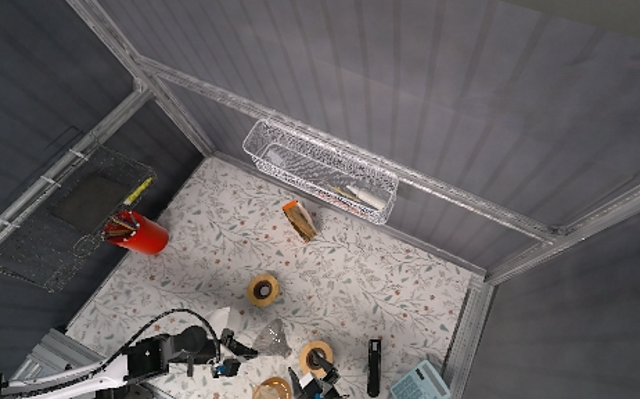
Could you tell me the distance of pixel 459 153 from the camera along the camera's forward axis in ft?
1.96

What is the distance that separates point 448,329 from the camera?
101.1 cm

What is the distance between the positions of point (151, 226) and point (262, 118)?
22.77 inches

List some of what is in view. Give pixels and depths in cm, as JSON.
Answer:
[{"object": "red bin", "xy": [148, 230], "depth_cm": 120.4}, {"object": "black stapler", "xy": [374, 352], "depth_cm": 99.0}, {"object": "light blue desk calculator", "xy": [427, 388], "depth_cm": 94.2}, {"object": "grey glass dripper", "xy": [276, 344], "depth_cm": 94.6}, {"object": "white mesh basket", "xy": [279, 161], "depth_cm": 95.6}]

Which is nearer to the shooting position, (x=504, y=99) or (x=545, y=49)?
(x=545, y=49)

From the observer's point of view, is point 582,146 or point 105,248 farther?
point 105,248

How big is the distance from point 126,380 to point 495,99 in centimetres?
91.5

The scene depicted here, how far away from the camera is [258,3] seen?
0.54 meters

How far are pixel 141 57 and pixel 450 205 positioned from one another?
938 mm

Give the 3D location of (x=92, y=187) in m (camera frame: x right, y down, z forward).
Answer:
(-0.595, -0.039, 1.079)

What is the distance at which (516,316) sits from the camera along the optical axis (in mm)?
760

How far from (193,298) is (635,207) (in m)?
1.21

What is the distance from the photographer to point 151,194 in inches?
52.76

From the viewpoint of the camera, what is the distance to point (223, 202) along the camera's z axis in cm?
133.2

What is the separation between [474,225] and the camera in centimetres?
83.7

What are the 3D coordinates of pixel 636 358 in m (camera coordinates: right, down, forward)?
(0.385, 0.193, 0.330)

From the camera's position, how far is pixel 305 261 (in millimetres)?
1188

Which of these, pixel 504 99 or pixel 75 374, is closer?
pixel 504 99
